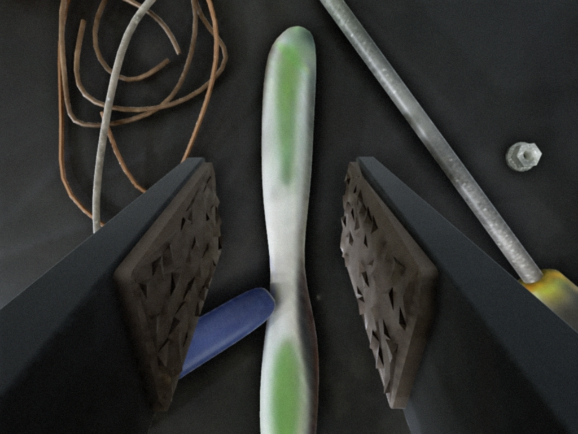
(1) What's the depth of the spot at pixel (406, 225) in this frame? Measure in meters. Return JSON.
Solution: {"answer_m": 0.045}
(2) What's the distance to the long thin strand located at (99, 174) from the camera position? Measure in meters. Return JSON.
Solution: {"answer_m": 0.095}
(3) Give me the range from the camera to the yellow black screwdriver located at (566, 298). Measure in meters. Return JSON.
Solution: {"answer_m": 0.084}
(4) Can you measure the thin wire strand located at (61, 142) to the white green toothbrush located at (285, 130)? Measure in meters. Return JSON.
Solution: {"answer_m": 0.071}
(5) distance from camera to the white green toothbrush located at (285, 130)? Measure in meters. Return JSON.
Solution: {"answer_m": 0.095}
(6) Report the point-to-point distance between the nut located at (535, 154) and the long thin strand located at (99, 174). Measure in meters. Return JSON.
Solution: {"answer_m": 0.134}
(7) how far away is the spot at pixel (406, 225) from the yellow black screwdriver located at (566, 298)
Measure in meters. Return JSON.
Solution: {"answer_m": 0.072}
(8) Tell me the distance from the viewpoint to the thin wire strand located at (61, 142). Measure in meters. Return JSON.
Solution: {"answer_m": 0.100}
